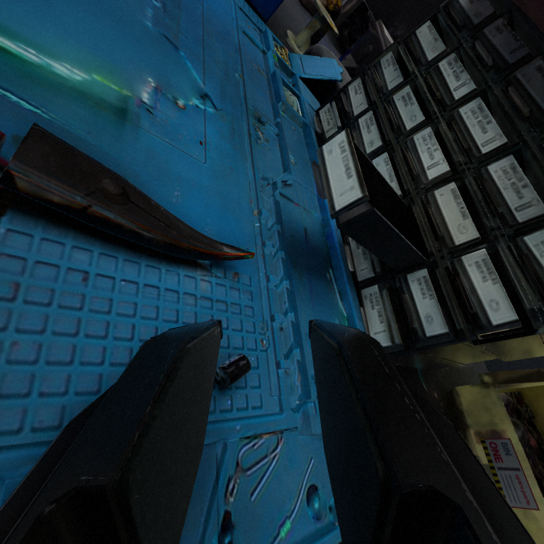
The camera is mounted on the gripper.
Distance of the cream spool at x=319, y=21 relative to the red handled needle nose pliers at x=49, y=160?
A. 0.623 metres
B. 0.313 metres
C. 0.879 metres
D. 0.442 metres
D.

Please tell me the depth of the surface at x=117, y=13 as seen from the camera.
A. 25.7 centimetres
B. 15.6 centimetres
B.

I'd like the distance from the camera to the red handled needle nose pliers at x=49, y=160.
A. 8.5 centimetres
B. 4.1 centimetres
A.

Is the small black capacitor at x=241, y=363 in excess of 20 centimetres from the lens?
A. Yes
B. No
B.

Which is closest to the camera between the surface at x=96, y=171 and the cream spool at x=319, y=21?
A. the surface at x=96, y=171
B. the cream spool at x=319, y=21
A.

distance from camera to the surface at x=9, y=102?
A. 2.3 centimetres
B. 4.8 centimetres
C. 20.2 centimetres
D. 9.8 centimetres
D.

